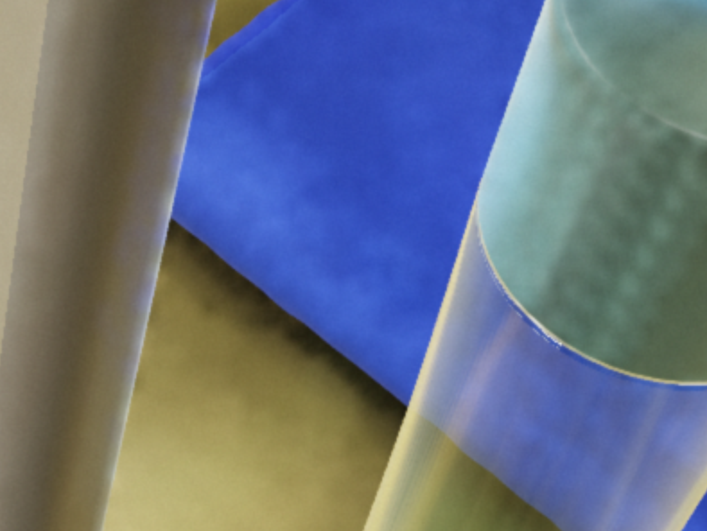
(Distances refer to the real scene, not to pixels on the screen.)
Pixel column 600, row 24 and pixel column 427, row 36 are 15.8 cm apart.
Weighing pixel column 155, row 488 against pixel column 600, row 221 for camera distance, the nearer is pixel column 600, row 221.
Pixel column 600, row 24 lies at roughly 21.7 cm from the camera.
